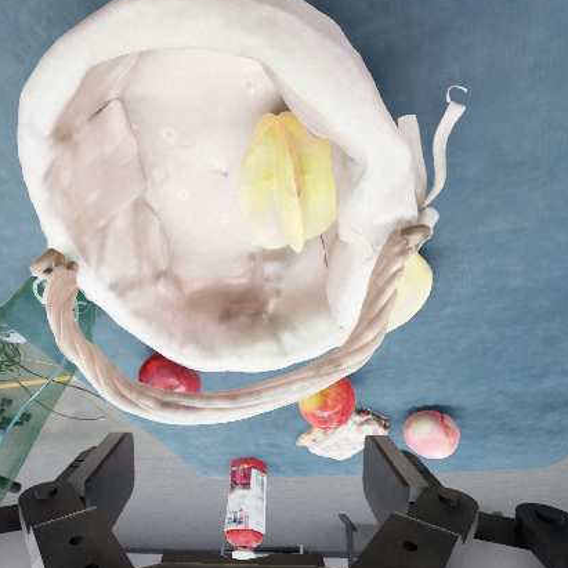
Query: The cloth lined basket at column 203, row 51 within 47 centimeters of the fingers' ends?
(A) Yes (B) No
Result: (A) Yes
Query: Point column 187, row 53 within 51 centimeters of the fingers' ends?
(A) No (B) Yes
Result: (B) Yes
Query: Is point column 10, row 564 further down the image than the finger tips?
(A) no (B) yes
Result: (B) yes
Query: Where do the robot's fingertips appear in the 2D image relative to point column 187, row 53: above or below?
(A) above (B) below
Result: (B) below
